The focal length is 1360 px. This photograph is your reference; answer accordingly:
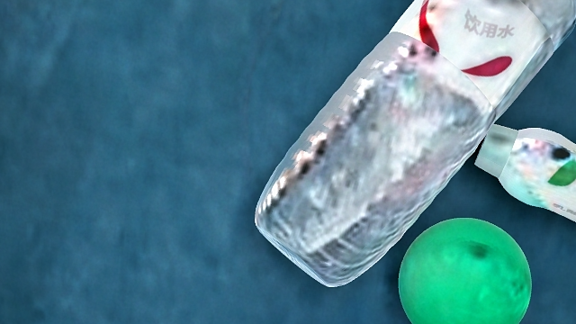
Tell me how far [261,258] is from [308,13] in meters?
0.132

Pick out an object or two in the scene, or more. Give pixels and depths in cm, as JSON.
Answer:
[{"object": "clear plastic bottle", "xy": [404, 116], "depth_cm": 63.4}]

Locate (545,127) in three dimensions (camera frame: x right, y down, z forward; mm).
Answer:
(133, -18, 702)

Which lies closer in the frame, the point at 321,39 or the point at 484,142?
the point at 484,142

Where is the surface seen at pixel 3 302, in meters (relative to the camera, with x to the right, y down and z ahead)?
(-0.144, 0.071, 0.691)

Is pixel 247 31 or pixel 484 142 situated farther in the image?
pixel 247 31

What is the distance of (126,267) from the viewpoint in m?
0.693

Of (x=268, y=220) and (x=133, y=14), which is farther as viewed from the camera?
(x=133, y=14)

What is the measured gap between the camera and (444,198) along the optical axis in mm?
696

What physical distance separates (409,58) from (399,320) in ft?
0.443

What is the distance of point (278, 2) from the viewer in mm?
719

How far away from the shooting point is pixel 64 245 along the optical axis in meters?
0.696

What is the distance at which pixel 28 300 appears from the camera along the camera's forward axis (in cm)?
69.1

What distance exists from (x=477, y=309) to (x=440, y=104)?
9.6 centimetres

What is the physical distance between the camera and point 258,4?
2.359ft

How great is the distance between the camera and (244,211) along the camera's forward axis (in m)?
0.697

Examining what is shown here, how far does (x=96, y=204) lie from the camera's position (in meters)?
0.700

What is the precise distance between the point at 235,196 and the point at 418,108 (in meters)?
0.117
